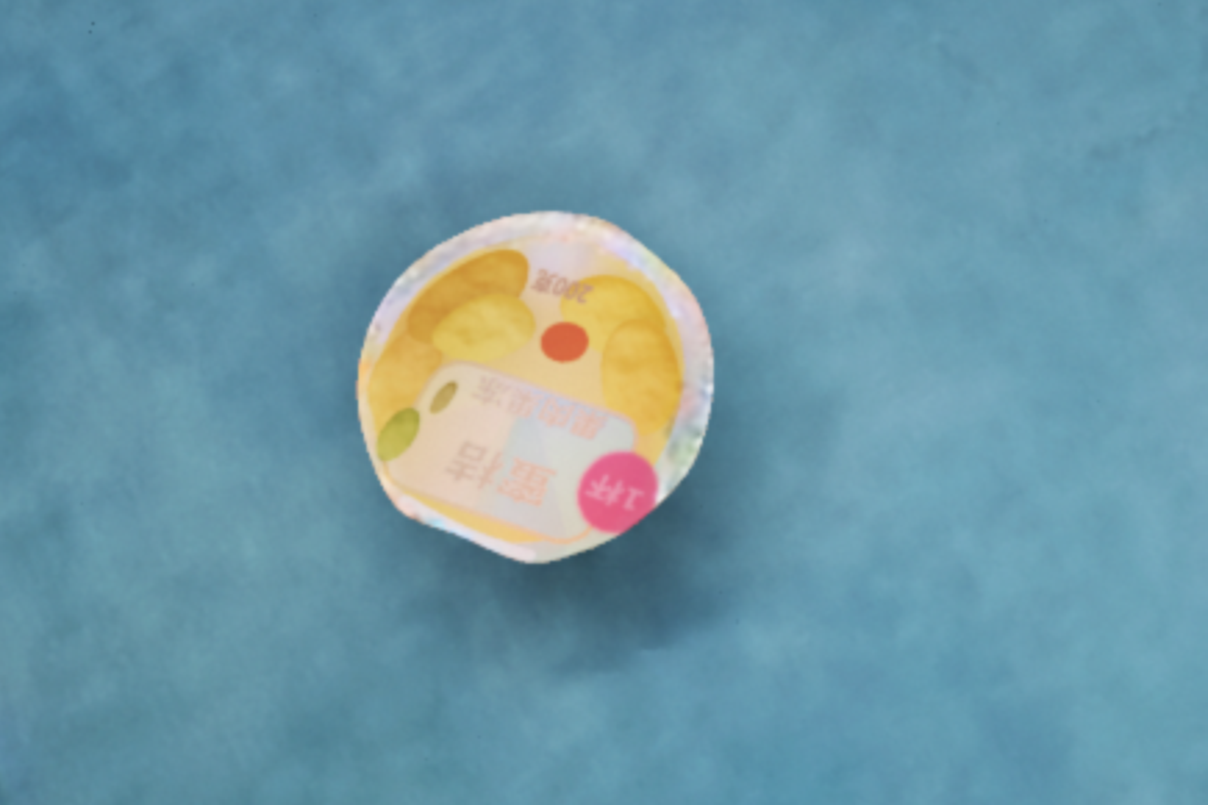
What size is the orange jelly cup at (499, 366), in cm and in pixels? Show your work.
Actual size ~ 9.1 cm
Opposite edges: (375, 316), (699, 446)
Apparent size = sqrt((699 - 375)**2 + (446 - 316)**2) = 349 px
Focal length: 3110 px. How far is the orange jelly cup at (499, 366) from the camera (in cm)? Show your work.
Distance from the camera = focal length * actual size / apparent size = 3110 * 9.1 / 349 = 81.1 cm
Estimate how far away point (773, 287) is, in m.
0.834
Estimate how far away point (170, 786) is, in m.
0.824
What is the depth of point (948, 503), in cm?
80.9
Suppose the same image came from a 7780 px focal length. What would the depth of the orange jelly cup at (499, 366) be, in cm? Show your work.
Distance from the camera = focal length * actual size / apparent size = 7780 * 9.1 / 349 = 202.9 cm
